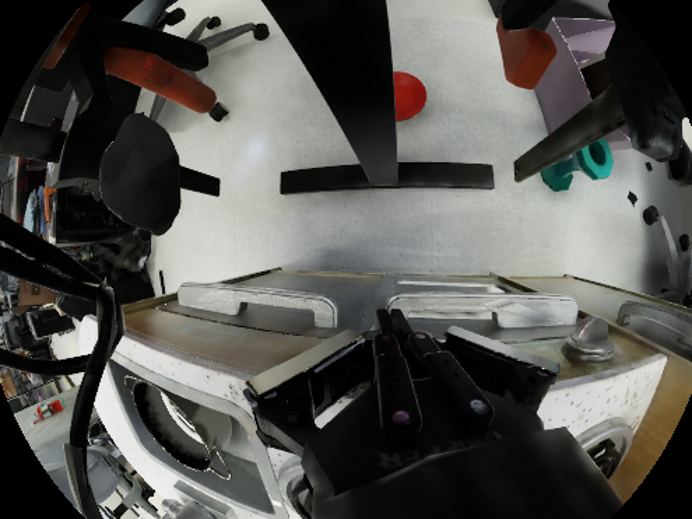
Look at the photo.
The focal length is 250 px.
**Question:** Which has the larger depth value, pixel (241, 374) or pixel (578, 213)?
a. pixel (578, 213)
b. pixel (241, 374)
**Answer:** a

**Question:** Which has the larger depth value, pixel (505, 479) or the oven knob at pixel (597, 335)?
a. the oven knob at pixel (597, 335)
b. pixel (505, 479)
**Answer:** a

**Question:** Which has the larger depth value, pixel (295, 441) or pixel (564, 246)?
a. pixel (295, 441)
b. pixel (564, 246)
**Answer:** b

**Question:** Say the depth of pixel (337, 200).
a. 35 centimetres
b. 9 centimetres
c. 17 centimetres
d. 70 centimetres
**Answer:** d

